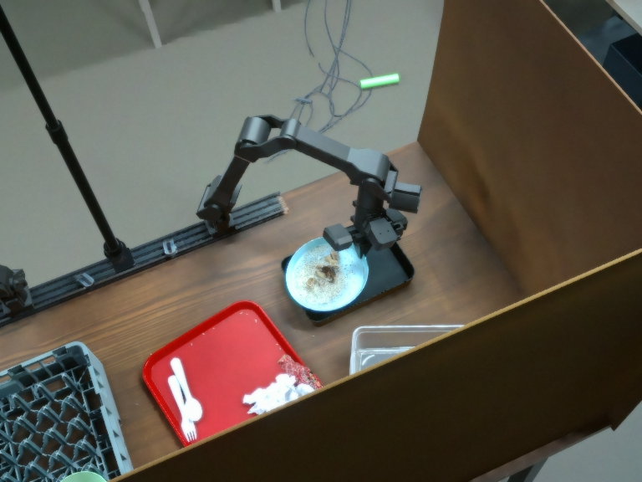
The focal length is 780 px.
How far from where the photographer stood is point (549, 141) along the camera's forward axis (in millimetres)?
1401

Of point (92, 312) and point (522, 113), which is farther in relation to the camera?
point (92, 312)

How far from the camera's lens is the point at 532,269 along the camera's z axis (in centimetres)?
168.3

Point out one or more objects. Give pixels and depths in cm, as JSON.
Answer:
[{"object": "red tray", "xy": [236, 369], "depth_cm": 171.3}, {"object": "white spoon", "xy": [193, 411], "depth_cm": 166.5}, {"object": "light blue plate", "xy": [294, 262], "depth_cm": 177.1}, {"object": "gray dishwasher rack", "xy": [77, 350], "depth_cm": 167.5}, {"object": "white crumpled napkin", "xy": [283, 385], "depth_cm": 165.6}]

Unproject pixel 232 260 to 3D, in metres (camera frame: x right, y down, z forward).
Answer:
(-0.210, 0.047, 1.866)

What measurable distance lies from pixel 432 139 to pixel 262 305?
23.00 inches

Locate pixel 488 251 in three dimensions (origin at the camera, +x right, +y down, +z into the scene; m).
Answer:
(0.395, 0.025, 1.844)

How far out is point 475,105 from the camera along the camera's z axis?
1.624 meters

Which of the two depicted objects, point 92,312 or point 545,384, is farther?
point 92,312

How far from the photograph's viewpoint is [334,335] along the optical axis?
174.8cm

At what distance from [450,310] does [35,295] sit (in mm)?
960

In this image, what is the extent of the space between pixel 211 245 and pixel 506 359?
1.032 meters

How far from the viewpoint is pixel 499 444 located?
1408 millimetres

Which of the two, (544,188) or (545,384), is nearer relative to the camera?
(545,384)

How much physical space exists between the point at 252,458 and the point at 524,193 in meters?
0.901

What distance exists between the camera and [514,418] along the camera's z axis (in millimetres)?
1296

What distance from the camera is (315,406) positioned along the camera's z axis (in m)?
0.856

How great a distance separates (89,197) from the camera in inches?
65.31
